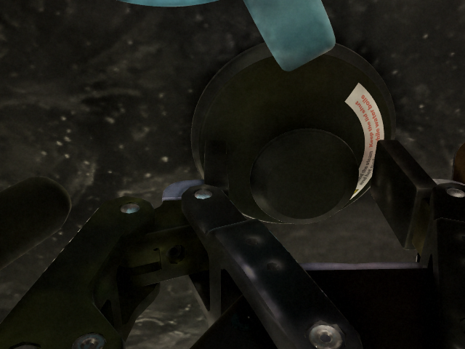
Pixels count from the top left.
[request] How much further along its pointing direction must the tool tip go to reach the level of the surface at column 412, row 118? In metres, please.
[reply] About 0.028 m, forward only.
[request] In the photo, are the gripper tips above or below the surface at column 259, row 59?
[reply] In the photo, the gripper tips are below the surface at column 259, row 59.
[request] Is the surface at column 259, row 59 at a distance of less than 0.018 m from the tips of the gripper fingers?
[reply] no
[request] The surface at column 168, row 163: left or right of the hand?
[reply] Left, no doubt.
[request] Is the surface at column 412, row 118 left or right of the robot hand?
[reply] That's right.
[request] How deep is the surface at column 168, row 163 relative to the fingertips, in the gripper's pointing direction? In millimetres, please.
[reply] 31 mm forward.
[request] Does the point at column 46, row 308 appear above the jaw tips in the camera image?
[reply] No.
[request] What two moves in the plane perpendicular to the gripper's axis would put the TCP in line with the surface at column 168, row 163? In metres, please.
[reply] It's 0.051 m left and 0.016 m down.
